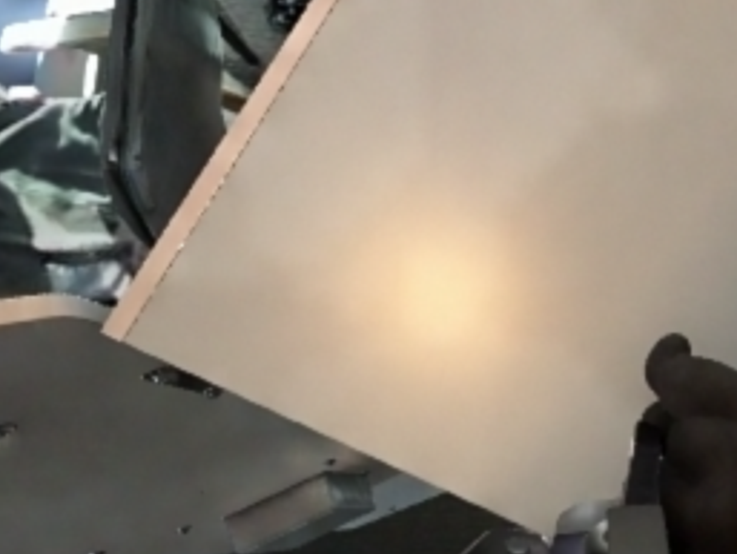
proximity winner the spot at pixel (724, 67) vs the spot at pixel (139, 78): spot at pixel (724, 67)
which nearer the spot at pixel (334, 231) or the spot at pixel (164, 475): spot at pixel (334, 231)
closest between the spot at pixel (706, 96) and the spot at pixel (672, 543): spot at pixel (672, 543)
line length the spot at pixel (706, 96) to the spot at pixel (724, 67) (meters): 0.014
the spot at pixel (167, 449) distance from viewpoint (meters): 0.433
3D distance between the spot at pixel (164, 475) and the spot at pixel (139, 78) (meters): 0.814
